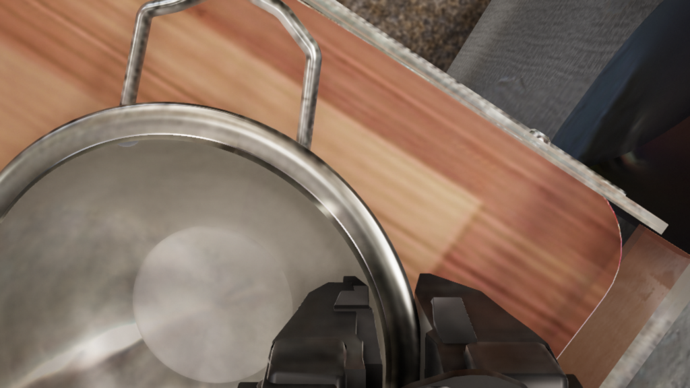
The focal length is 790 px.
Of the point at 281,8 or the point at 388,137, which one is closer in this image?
the point at 281,8

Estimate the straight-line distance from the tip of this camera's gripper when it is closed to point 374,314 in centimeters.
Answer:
0.6

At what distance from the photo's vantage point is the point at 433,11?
69.9 cm

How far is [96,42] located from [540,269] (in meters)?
0.12

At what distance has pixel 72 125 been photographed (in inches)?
5.89

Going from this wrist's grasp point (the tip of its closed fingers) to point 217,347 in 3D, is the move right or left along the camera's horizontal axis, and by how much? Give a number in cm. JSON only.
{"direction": "left", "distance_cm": 3.9}

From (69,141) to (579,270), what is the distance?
0.13m

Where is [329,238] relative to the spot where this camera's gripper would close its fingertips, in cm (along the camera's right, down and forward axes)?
(-1.2, -2.1, 0.7)

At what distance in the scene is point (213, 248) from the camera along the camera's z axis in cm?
18.0

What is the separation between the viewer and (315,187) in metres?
0.14

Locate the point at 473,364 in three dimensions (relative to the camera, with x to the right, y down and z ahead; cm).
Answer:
(1.9, 2.5, 11.6)

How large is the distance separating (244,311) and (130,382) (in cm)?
3.4

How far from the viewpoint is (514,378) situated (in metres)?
0.11

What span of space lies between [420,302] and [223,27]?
0.282ft

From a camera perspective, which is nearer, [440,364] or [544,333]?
[440,364]

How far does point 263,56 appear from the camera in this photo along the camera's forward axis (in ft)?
0.63

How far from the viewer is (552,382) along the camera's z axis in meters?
0.11

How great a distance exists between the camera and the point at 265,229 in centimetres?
17.7

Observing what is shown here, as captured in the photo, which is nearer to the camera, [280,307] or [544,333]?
[280,307]

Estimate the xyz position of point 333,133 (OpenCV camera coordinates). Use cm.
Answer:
(-0.3, -1.5, 19.5)

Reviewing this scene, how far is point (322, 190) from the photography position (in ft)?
0.47

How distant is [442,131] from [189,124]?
2.84 inches

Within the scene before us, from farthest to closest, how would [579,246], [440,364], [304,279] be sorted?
[579,246] > [304,279] > [440,364]

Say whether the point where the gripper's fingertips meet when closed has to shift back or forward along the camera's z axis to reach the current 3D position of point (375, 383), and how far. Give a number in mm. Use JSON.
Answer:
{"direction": "back", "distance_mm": 38}

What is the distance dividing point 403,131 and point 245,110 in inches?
1.55

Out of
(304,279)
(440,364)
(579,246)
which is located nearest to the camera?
(440,364)

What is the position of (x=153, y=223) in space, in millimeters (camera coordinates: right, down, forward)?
(-44, 7, 180)
